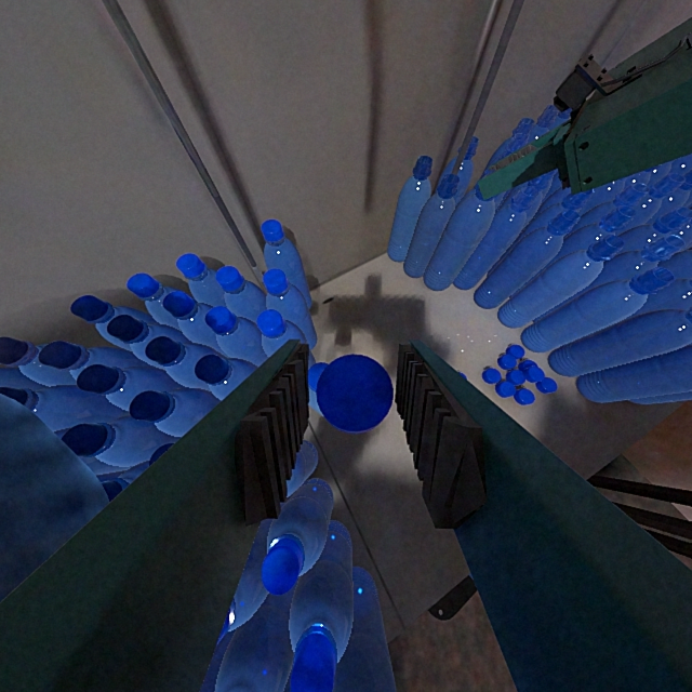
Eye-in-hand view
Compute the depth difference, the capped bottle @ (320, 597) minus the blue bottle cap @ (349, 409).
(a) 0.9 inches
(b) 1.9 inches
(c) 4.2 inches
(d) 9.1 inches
(c) 4.2 inches
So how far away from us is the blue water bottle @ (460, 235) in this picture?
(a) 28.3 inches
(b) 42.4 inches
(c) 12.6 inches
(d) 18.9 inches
(c) 12.6 inches
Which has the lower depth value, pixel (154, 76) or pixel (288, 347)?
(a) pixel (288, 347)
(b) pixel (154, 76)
(a) pixel (288, 347)
